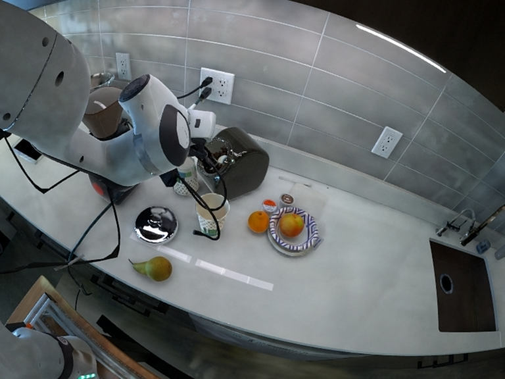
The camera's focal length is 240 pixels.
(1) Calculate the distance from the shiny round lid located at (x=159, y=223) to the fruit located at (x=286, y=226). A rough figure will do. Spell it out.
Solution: Thirty-seven centimetres.
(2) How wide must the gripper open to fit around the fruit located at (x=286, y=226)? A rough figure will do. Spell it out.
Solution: Eight centimetres.
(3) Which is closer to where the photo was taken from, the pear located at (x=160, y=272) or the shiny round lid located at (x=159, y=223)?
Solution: The pear.
